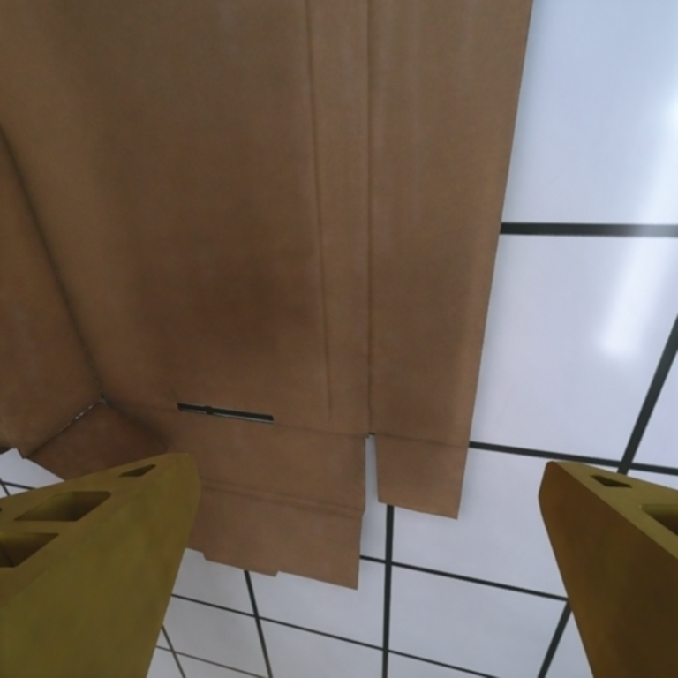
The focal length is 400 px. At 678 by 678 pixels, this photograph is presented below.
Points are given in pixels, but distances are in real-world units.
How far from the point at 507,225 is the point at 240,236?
0.335ft

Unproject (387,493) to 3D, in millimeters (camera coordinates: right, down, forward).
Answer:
(25, 81, 211)

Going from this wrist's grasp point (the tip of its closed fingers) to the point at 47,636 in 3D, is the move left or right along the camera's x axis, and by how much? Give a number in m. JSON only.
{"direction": "left", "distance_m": 0.044}

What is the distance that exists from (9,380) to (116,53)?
0.144m

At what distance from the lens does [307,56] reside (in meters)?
0.130

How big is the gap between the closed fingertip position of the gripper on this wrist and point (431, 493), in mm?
122

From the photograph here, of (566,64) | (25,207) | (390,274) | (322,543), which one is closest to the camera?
(566,64)

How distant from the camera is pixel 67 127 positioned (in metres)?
0.161

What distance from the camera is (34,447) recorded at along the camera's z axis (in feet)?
0.638

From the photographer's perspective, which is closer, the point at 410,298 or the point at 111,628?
the point at 111,628

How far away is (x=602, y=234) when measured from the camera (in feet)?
0.443

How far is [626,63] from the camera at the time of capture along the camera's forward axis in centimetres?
11.4

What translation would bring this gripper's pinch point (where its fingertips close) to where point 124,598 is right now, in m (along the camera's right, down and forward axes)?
(-0.043, 0.012, -0.028)

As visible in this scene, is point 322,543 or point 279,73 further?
point 322,543

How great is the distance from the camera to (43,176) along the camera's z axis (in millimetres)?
174

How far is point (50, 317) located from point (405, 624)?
0.283 metres

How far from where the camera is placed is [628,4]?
0.109 m

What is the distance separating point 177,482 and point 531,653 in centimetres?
27.8

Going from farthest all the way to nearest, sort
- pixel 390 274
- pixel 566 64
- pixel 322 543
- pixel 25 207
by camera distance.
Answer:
pixel 322 543
pixel 25 207
pixel 390 274
pixel 566 64

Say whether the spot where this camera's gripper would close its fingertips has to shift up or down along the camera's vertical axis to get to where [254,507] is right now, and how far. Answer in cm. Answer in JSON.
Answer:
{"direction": "down", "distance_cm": 6.8}

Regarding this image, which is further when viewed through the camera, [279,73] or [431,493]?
[431,493]

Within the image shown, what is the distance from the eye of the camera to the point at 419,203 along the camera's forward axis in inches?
5.56

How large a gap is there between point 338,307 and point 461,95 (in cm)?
8.5

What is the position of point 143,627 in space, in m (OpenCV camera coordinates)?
(-0.036, 0.053, 0.074)

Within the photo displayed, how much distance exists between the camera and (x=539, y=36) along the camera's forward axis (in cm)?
11.6

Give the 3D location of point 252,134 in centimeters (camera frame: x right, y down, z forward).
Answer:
(-3.1, -7.4, 14.5)

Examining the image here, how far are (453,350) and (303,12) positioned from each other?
12.7 centimetres
